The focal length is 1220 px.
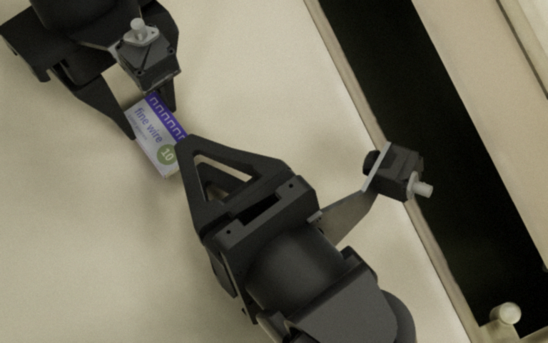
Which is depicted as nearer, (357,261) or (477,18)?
(357,261)

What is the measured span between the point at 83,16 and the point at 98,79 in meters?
0.040

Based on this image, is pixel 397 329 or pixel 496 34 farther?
pixel 496 34

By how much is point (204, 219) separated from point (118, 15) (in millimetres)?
129

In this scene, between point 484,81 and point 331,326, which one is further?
point 484,81

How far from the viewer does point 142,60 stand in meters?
0.658

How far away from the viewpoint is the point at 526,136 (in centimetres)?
80.1

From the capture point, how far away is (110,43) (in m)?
0.689

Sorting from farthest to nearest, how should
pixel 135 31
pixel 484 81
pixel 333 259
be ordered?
pixel 484 81 → pixel 333 259 → pixel 135 31

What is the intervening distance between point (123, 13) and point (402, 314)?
0.236 m

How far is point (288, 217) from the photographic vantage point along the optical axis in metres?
0.702

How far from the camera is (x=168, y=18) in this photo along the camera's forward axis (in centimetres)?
73.6

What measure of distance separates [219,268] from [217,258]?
0.032 meters

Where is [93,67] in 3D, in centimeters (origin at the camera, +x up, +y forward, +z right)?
(6.2, 72.4, -10.8)

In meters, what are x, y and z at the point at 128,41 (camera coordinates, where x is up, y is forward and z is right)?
(0.070, 0.662, -0.079)

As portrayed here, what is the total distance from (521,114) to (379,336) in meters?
0.225

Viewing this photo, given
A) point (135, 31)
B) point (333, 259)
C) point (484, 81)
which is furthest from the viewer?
point (484, 81)

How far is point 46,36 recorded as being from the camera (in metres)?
0.725

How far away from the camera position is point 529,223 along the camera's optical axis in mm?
764

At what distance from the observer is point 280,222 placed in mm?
700

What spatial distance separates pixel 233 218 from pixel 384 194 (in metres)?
0.104

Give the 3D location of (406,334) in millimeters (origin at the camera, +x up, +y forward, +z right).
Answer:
(-89, 664, 72)

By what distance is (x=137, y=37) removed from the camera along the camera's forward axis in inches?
25.93
